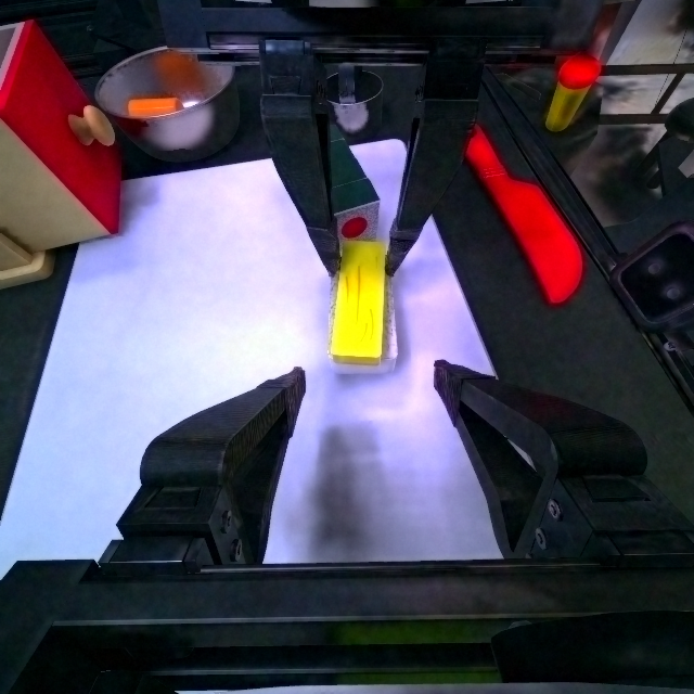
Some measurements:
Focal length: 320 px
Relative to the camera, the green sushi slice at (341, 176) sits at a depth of 8 inches.
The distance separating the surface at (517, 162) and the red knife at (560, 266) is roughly 5 inches.
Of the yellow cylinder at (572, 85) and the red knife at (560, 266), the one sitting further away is the yellow cylinder.
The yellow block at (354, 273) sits 7 inches from the camera.
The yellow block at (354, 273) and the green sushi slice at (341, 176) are 3 inches apart.
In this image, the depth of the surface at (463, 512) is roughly 6 inches.
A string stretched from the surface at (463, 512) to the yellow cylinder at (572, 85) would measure 26 inches.
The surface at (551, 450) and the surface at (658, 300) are 7 inches apart.
